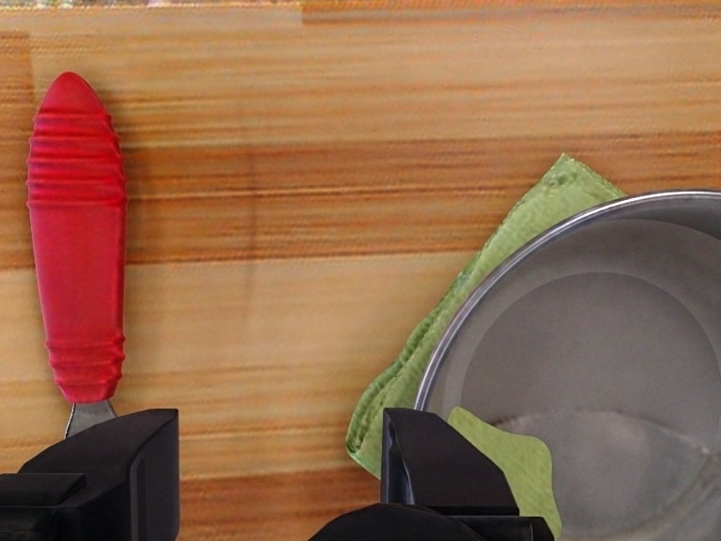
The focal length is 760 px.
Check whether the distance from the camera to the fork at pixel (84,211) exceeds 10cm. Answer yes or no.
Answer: Yes
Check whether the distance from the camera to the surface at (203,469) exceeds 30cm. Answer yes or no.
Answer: No
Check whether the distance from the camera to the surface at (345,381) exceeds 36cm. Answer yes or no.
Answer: No
